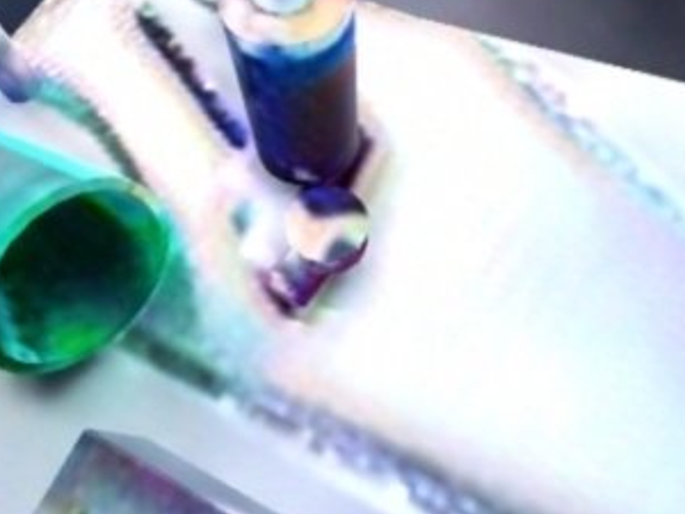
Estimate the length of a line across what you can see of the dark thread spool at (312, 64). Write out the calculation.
Actual size ≈ 2.9 cm
Edge pixels: (235, 71), (355, 61)
Apparent size = √((355 − 235)² + (71 − 61)²) = 120 px
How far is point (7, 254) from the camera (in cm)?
14.3
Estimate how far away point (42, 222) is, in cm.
14.8
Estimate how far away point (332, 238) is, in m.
0.121
